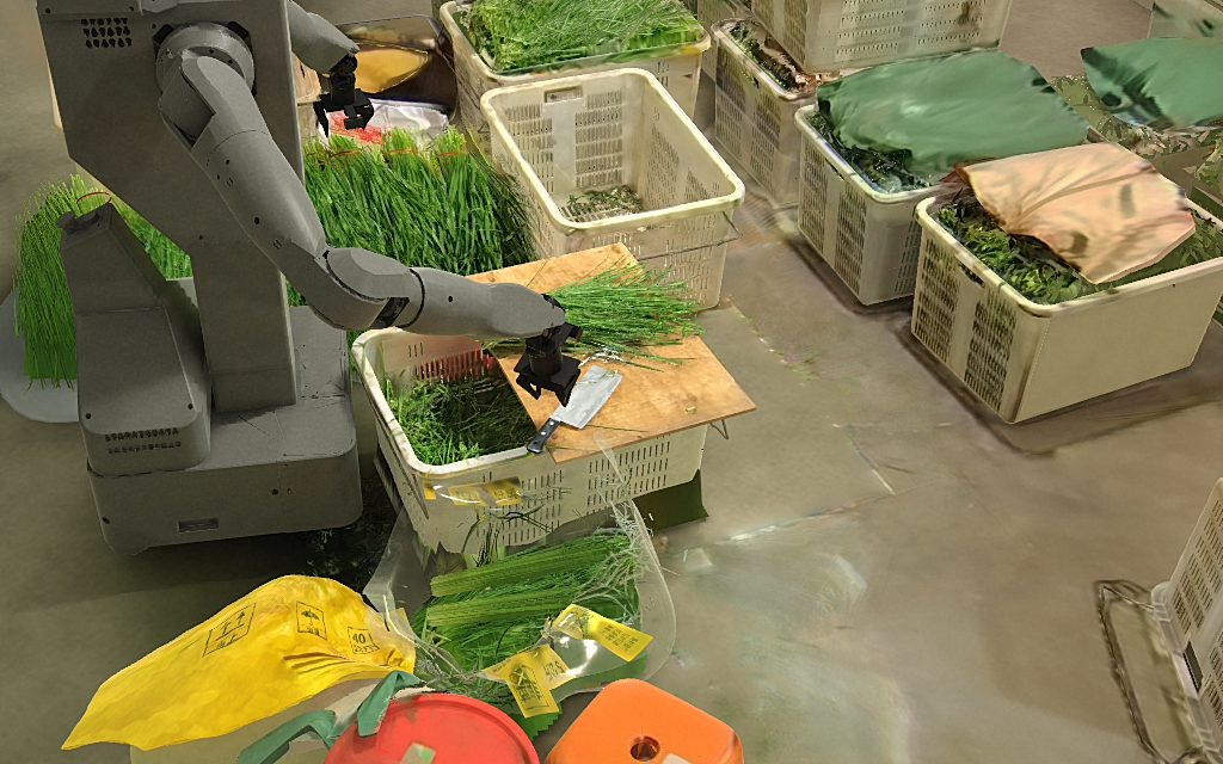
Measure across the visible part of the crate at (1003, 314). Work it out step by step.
True size: about 58.2 cm
Edge pixels: (1050, 150), (1083, 399)
Size in pixels = sqrt((1083 - 1050)^2 + (399 - 150)^2) = 251 px
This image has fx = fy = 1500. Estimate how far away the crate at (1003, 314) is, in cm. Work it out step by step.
Distance = focal length * true size / size in pixels = 1500 * 58.2 / 251 = 347.8 cm
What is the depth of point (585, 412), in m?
2.819
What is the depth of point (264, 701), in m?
2.261
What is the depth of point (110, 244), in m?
2.713
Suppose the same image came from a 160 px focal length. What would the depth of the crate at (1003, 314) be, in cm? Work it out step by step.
Distance = focal length * true size / size in pixels = 160 * 58.2 / 251 = 37.1 cm
